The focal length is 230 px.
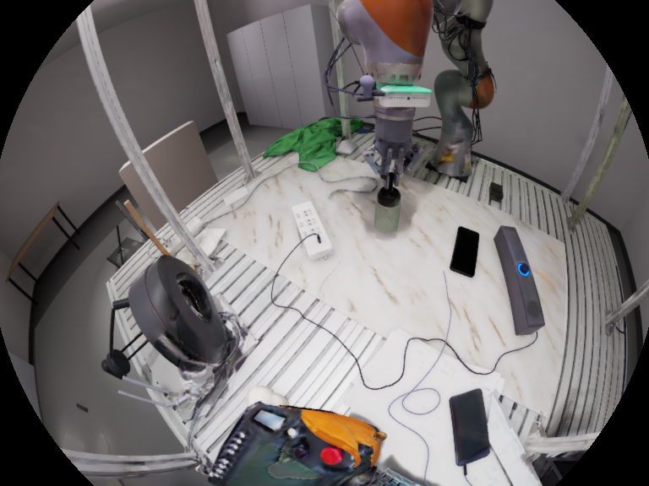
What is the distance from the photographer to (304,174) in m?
0.897

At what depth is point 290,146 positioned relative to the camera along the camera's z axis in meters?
1.040

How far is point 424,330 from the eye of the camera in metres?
0.448

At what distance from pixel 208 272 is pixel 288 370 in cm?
35.9

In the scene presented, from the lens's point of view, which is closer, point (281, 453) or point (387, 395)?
point (281, 453)

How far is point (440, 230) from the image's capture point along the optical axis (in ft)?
2.057

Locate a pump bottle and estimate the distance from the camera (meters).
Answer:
(384, 219), 0.557 meters

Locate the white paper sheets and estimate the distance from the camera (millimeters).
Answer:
[411, 449], 286 millimeters

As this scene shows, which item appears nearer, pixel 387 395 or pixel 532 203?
pixel 387 395

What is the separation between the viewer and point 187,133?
1619 mm

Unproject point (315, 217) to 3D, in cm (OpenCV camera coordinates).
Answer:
(-2.6, -7.6, 67.8)

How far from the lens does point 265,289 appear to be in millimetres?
570

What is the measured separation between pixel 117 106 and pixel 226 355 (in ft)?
1.857

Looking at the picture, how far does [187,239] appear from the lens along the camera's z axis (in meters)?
0.513

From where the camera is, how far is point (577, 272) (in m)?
0.437

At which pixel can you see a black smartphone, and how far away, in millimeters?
(473,435), 268 millimeters

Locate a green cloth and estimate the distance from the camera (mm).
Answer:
(317,138), 1038 mm

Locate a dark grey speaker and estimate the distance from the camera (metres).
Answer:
[512,245], 0.486 metres

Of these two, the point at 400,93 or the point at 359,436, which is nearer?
the point at 359,436

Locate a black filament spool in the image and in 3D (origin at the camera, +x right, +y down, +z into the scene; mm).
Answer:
(179, 350), at (-244, 182, 307)

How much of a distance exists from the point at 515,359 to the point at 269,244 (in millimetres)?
728

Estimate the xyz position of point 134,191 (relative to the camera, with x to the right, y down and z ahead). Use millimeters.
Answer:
(-1549, -417, 1407)

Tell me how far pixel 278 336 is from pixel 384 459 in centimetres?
34.7
